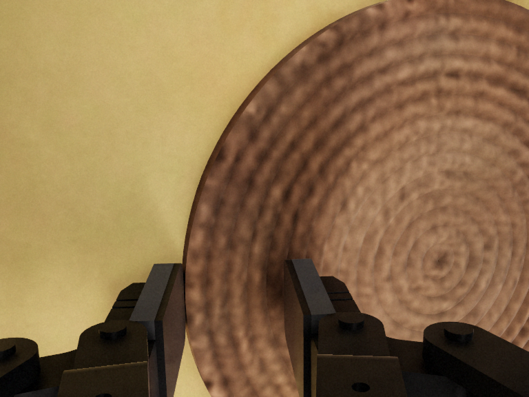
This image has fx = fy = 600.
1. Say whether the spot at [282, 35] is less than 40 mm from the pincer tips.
No
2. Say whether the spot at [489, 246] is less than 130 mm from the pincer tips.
Yes
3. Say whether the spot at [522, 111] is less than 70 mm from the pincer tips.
No
